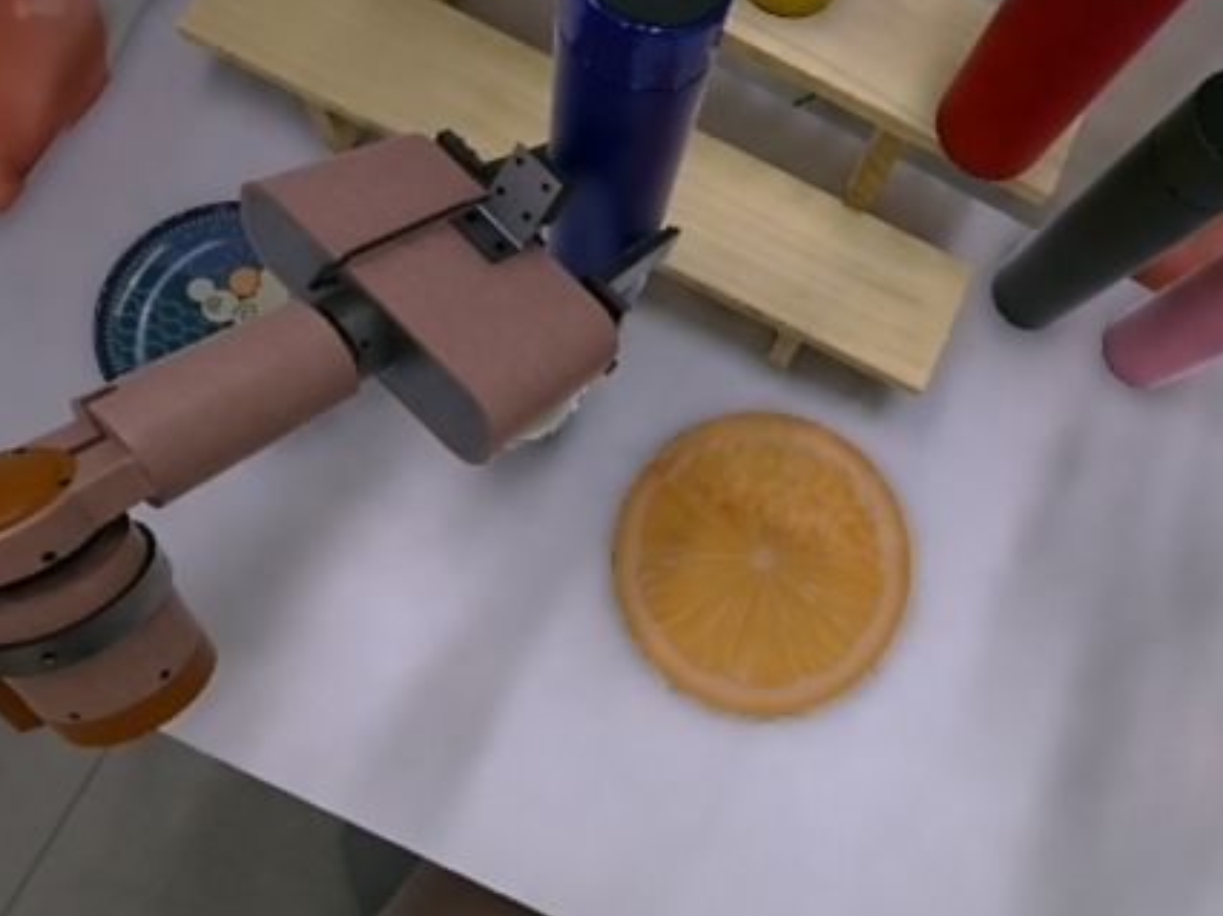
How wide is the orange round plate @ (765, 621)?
About 8in

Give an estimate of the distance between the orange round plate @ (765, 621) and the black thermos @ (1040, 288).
About 12in

